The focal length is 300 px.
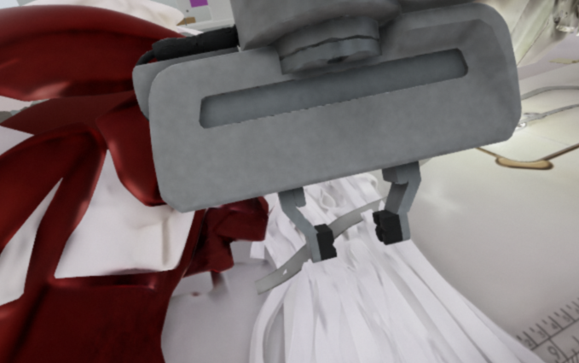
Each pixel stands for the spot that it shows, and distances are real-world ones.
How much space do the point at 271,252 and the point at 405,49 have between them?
0.164 meters

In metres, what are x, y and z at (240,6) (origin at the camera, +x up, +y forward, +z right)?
(0.084, 0.147, -0.023)

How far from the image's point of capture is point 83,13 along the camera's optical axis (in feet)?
0.565

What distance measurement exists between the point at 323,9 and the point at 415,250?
16.4 cm

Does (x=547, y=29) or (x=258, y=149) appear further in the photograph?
(x=547, y=29)

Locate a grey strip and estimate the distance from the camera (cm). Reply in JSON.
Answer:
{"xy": [296, 266], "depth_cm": 21.1}

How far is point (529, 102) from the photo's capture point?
43.2 cm

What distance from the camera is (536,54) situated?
32.6 cm

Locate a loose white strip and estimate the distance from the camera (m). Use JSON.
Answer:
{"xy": [385, 344], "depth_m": 0.156}

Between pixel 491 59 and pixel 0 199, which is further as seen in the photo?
pixel 491 59

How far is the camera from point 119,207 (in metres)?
0.165

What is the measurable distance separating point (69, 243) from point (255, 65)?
0.412ft

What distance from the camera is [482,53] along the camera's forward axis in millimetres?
161

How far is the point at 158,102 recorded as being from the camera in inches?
5.84

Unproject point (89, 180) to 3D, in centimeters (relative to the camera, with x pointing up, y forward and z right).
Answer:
(0.0, 15.6, -10.3)

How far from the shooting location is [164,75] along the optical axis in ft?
0.487

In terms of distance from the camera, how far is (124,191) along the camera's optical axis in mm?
169

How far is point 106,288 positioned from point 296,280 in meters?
0.112

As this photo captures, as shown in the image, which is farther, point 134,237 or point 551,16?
point 551,16
